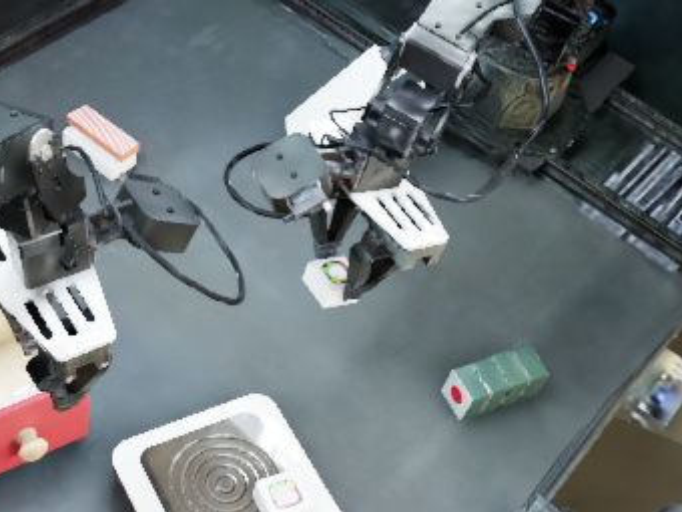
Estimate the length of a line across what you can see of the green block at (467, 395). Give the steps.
Actual size ≈ 4.9 cm
Edge pixels: (451, 371), (479, 413)
Size in pixels = √((479 − 451)² + (413 − 371)²) = 50 px
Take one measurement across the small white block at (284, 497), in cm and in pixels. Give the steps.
Actual size ≈ 4.1 cm
Edge pixels: (259, 507), (306, 490)
Size in pixels = √((306 − 259)² + (507 − 490)²) = 50 px
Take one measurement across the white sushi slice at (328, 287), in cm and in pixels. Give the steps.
Actual size ≈ 4.3 cm
Edge pixels: (323, 259), (333, 307)
Size in pixels = √((333 − 323)² + (307 − 259)²) = 49 px
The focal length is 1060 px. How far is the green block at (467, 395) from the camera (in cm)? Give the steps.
Distance = focal length × actual size ÷ size in pixels = 1060 × 4.9 ÷ 50 = 103.9 cm
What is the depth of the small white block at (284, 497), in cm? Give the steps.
Distance = focal length × actual size ÷ size in pixels = 1060 × 4.1 ÷ 50 = 86.9 cm
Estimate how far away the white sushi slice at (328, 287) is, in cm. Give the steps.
Distance = focal length × actual size ÷ size in pixels = 1060 × 4.3 ÷ 49 = 93.0 cm
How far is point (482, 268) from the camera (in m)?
1.120
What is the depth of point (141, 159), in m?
1.119
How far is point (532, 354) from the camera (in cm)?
101.6
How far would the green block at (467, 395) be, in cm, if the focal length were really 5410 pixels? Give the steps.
Distance = focal length × actual size ÷ size in pixels = 5410 × 4.9 ÷ 50 = 530.2 cm
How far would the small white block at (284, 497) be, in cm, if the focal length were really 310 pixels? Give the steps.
Distance = focal length × actual size ÷ size in pixels = 310 × 4.1 ÷ 50 = 25.4 cm
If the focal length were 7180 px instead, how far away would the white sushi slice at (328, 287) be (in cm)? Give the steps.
Distance = focal length × actual size ÷ size in pixels = 7180 × 4.3 ÷ 49 = 630.1 cm
